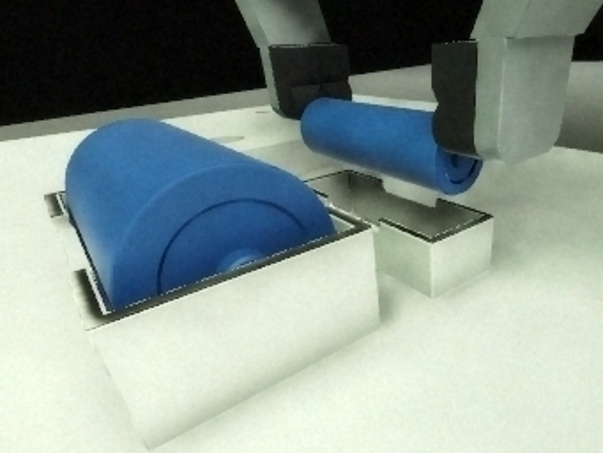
The distance between the camera and the small blue cylinder seen at (x=340, y=122) comes out to 0.098 meters.
Of the spot at (x=501, y=2) and the spot at (x=0, y=206), the camera is farther from the spot at (x=0, y=206).
In the real scene, the spot at (x=0, y=206) and the small blue cylinder seen at (x=340, y=122) are separated by 0.141 meters, point to point.
The camera is separated from the spot at (x=375, y=191) by 0.114 meters.
As far as I can tell, the spot at (x=524, y=390) is 0.052 meters from the camera.
The camera is separated from the spot at (x=322, y=393) by 0.061 meters.
Measured from the camera, the spot at (x=170, y=188) is 0.057 meters away.
